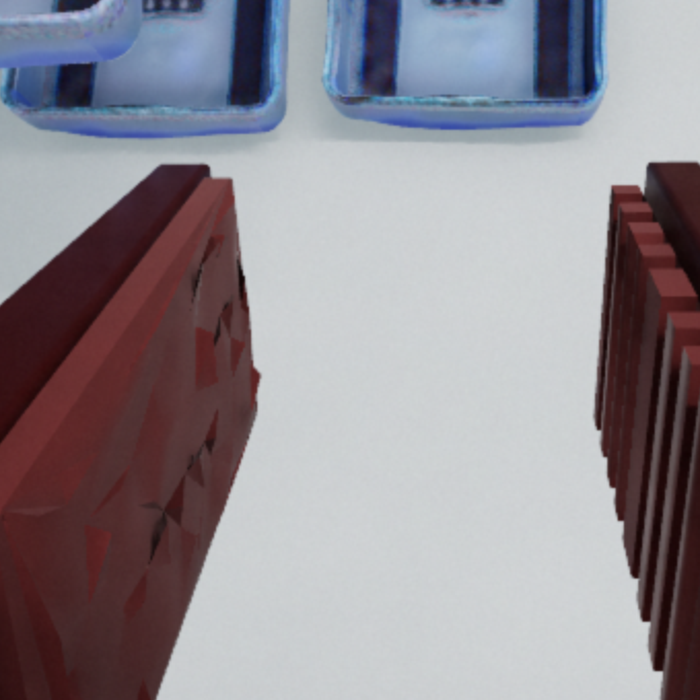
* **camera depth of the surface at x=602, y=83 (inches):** 8
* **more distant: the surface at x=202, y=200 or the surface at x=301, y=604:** surface at x=301, y=604
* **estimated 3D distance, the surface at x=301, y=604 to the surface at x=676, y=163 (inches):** 6
